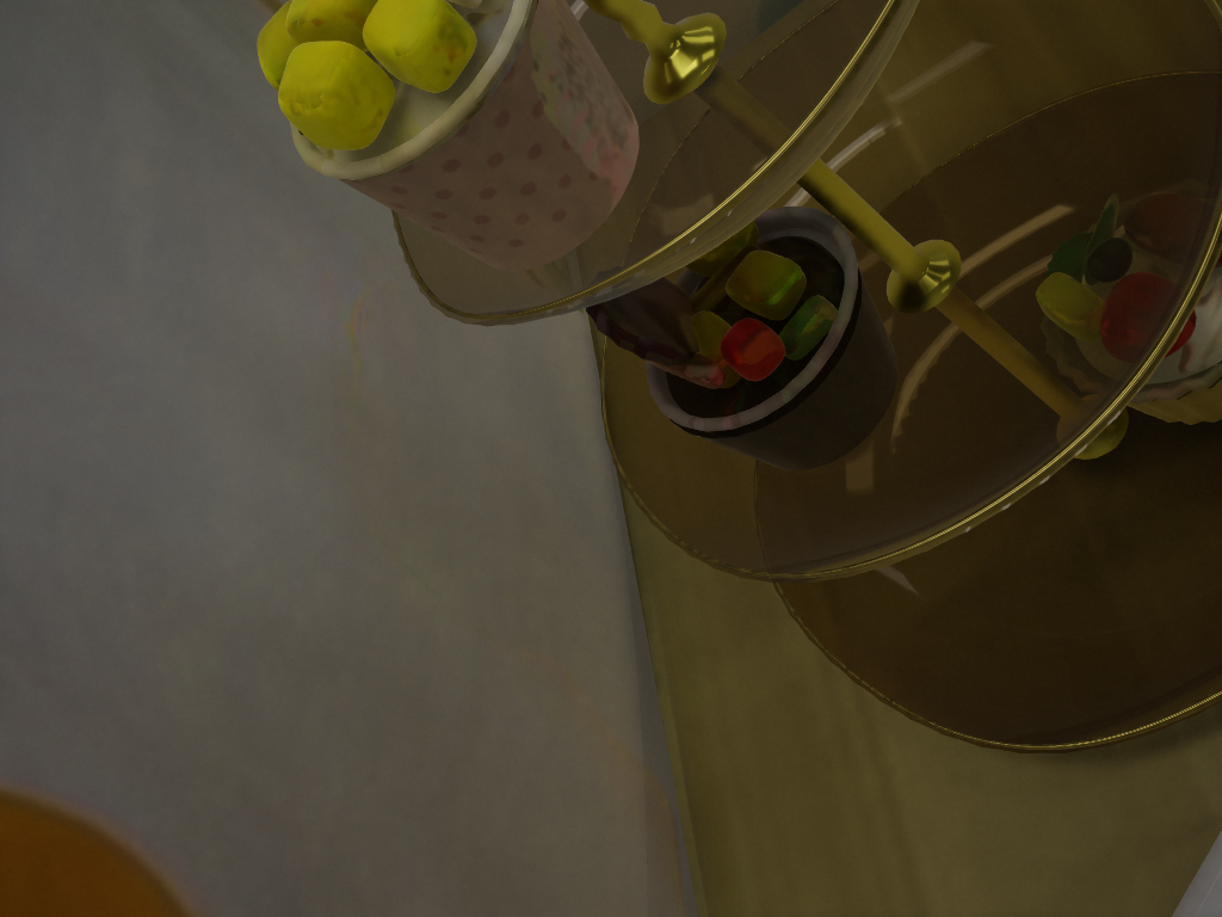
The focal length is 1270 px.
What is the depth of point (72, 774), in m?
0.251
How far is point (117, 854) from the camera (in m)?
0.249
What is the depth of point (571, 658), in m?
0.481
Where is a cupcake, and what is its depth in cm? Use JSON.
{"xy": [426, 91], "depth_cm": 25.1}
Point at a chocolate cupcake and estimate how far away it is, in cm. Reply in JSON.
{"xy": [798, 357], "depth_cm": 32.1}
